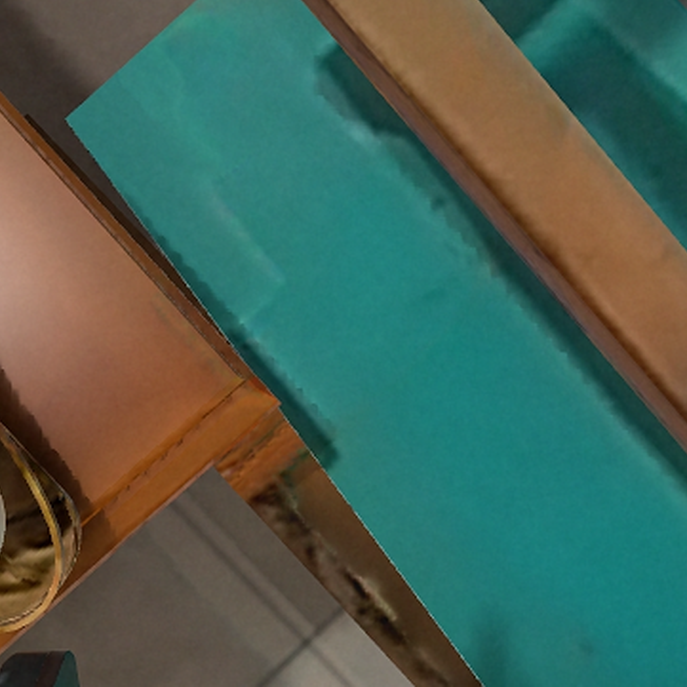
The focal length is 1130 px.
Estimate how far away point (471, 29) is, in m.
0.356
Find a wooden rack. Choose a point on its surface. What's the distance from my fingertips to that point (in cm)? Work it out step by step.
Where the fingertips would meet: at (467, 628), depth ≈ 13.5 cm
Wooden rack: at (432, 86), depth ≈ 35.3 cm
Ahead = object depth − fingertip depth = 35.3 − 13.5 = 21.8 cm
Right of the fingertips ≈ 0.4 cm
Down from the fingertips ≈ -11.0 cm
Straight-line distance = √(ahead² + right² + down²) = √(21.8² + 0.4² + (-11.0)²) = 24.4 cm
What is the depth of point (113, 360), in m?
0.415
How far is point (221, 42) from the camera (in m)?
0.558
